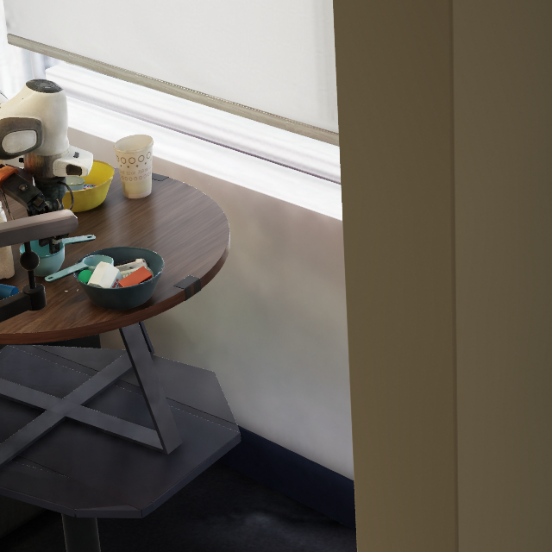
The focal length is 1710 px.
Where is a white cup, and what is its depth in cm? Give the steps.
Location: (138, 148)
Edges: (133, 134), (133, 198)
Size in pixels = 198 - 134 = 64 px
True size: about 14.0 cm
Distance from the camera = focal length * true size / size in pixels = 1710 * 14.0 / 64 = 374.1 cm
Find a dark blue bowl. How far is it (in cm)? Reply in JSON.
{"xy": [141, 293], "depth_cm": 324.5}
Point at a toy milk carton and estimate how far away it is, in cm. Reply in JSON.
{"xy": [103, 279], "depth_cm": 322.9}
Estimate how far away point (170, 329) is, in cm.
464.8
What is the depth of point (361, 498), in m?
1.581
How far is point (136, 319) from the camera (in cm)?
326.8
